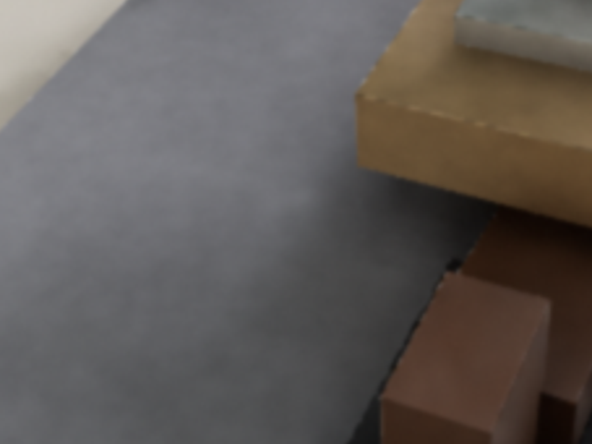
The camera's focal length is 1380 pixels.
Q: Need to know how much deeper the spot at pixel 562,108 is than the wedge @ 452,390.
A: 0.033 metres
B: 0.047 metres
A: B
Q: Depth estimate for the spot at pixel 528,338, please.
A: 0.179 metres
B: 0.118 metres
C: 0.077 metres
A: A
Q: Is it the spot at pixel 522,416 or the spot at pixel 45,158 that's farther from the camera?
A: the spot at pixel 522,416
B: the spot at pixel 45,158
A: B
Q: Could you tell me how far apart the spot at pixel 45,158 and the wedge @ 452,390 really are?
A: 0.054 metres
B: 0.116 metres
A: B
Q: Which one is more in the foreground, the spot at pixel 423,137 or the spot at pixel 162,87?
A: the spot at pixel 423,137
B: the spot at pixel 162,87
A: A
